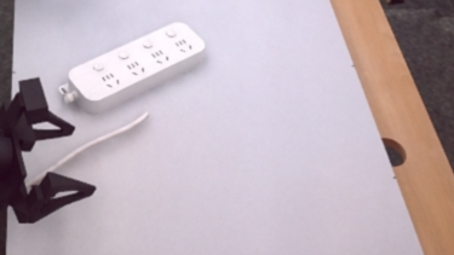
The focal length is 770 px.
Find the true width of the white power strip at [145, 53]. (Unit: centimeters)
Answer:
7.4 centimetres.
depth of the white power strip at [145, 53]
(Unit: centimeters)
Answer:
109.3 centimetres.
